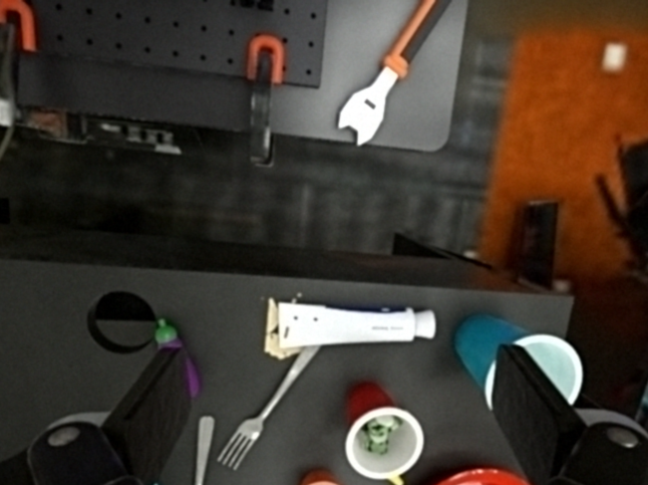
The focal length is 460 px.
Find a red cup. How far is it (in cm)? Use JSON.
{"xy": [363, 461], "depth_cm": 47.4}
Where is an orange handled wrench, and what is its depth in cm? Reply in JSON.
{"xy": [360, 112], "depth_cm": 45.9}
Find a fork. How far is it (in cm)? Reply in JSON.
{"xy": [253, 429], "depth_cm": 54.2}
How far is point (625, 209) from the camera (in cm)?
134.9
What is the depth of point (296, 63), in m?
0.441
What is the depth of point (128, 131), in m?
1.114
